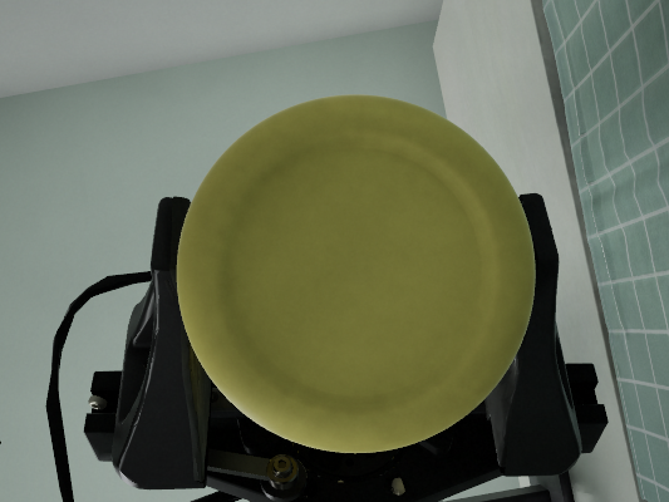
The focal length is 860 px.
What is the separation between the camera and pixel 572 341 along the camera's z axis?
82.6cm

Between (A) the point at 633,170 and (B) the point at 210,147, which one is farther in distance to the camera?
(B) the point at 210,147

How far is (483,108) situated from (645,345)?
50.3cm

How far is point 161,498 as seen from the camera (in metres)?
1.402

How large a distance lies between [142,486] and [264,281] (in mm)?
110

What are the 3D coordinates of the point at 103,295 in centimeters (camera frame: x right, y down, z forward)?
(-37.7, 7.3, 140.4)

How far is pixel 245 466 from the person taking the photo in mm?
230

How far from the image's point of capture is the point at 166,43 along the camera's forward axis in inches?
50.06

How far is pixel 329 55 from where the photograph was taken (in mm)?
1403

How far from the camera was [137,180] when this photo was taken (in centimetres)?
140.5

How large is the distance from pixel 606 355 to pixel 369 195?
636 mm

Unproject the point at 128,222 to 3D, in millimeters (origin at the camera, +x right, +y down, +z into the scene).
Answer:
(-336, -46, 1405)

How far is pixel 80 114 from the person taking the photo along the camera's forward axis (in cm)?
140.6

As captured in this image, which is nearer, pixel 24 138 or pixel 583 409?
pixel 583 409

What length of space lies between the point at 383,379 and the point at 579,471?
82.9cm

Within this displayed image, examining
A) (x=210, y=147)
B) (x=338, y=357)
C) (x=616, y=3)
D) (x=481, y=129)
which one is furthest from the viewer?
(x=210, y=147)

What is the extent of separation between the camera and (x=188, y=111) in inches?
55.30

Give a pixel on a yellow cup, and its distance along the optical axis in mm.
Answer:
(387, 269), 133 mm
